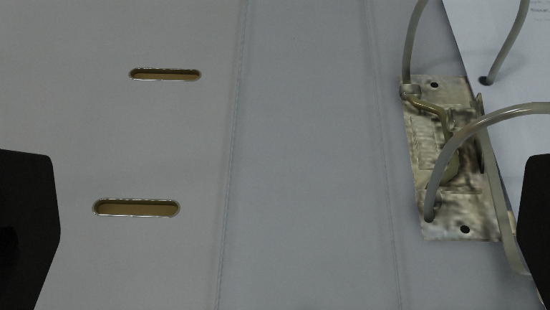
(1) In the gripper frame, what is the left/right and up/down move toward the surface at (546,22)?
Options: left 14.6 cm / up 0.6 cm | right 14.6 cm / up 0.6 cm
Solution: right 14.6 cm / up 0.6 cm
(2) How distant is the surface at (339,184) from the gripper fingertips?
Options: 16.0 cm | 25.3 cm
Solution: 16.0 cm
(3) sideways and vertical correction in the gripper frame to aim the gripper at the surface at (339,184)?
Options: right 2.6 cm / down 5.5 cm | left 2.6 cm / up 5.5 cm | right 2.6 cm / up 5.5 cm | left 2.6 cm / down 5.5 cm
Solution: right 2.6 cm / down 5.5 cm
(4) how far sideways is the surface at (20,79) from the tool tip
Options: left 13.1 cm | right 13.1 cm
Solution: left 13.1 cm
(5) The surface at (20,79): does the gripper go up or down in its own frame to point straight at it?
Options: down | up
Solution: down
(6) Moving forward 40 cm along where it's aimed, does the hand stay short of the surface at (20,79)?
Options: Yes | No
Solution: No
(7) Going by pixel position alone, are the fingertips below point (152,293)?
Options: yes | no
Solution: no
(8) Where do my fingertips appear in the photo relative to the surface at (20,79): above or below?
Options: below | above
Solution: below
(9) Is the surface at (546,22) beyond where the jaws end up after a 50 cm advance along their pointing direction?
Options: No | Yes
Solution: No
